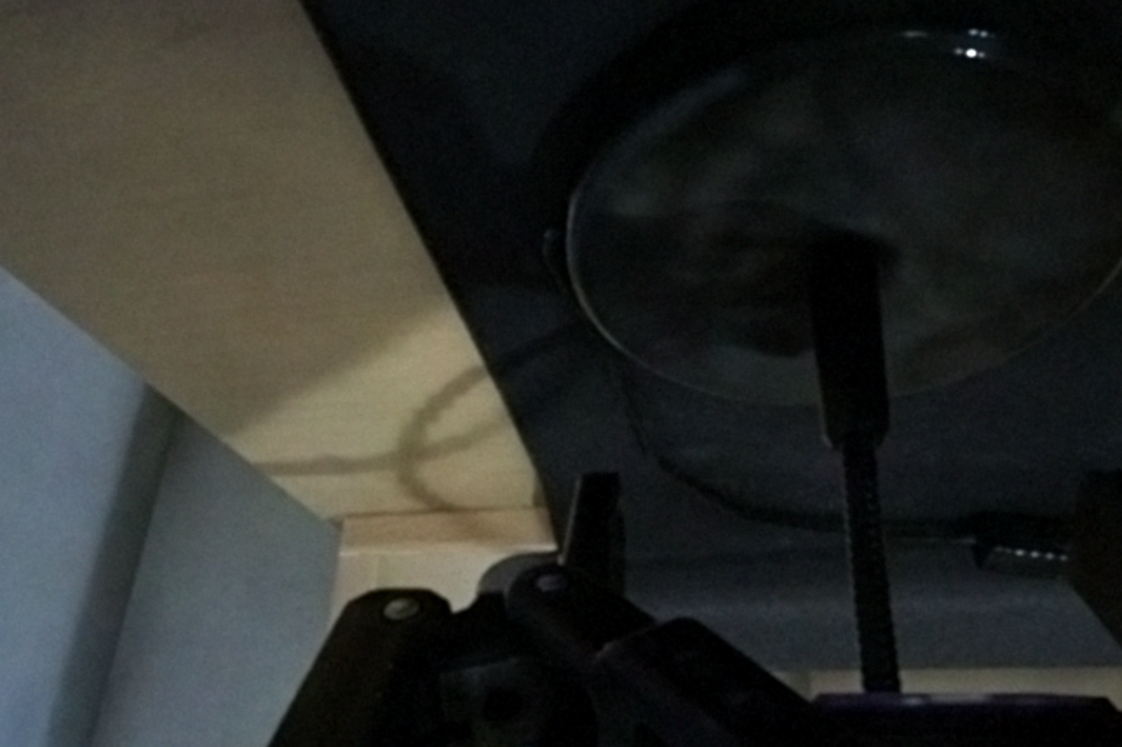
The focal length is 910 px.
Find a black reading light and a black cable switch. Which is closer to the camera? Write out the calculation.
Black reading light: pixel (854, 133), depth ≈ 16.3 cm
Black cable switch: pixel (1046, 556), depth ≈ 32.8 cm
Depths: 16.3 < 32.8
Closer to the camera: black reading light
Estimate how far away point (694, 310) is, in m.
0.214
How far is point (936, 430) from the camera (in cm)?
30.9
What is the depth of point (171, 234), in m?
0.233
